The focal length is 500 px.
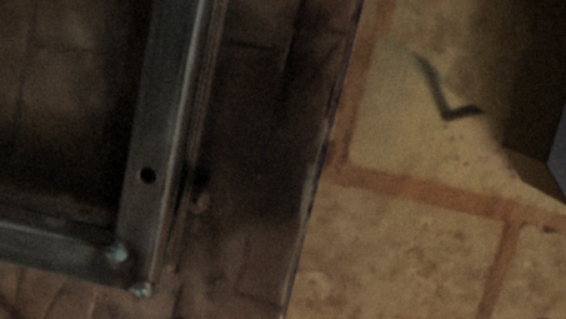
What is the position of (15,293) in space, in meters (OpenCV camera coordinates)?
(-0.117, 0.059, 0.226)

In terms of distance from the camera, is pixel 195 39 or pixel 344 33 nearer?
pixel 195 39

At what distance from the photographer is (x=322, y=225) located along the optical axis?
1067 mm

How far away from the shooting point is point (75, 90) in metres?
0.208

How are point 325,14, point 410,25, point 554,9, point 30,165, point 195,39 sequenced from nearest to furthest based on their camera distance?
point 195,39, point 325,14, point 30,165, point 554,9, point 410,25

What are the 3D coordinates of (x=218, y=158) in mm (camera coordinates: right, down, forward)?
(-26, 0, 207)

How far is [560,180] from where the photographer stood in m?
0.775

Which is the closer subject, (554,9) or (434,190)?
(554,9)

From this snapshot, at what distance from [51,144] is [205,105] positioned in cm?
6.9

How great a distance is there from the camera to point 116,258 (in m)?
0.178

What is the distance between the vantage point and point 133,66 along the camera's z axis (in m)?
0.204

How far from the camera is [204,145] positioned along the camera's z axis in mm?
207

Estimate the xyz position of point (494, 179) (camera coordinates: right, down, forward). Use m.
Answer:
(0.444, 0.042, 1.019)

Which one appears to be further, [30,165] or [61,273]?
[30,165]

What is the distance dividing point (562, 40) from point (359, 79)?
1.223 ft

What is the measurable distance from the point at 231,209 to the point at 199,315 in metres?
0.051

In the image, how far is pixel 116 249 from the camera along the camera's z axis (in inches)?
6.98

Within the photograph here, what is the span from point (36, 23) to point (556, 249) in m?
1.104

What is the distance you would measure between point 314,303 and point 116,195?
0.946 meters

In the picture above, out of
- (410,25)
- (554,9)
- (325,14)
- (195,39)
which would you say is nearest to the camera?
(195,39)

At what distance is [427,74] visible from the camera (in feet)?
3.266

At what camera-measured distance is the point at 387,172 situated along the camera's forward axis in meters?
1.035

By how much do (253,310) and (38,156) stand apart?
11.0 cm
